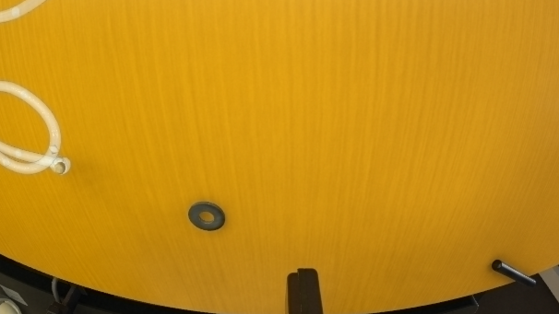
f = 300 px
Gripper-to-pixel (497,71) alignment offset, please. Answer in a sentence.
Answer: Aiming the tool tip at pixel (497,71) without moving forward requires 10.6 cm right and 6.4 cm up.
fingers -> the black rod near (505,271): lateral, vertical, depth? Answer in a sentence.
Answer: The hand-frame displacement from the fingertips to the black rod near (505,271) is 18.7 cm right, 9.9 cm down and 4.7 cm forward.
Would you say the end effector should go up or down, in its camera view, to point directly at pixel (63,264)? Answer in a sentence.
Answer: To aim directly at pixel (63,264), the end effector must shift, in its own camera frame, down.
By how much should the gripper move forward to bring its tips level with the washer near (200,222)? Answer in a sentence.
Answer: The forward offset of the washer near (200,222) from the gripper's fingertips along the approach axis is 5.6 cm.
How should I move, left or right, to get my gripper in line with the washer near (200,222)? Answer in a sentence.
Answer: The washer near (200,222) lies to the gripper's left.
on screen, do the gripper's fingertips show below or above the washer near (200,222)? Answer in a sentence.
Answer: In the image, the gripper's fingertips are below the washer near (200,222).
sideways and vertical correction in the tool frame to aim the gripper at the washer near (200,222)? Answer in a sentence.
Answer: To line the gripper up with the washer near (200,222) in its own frame, it should move 4.9 cm left and 2.3 cm down.
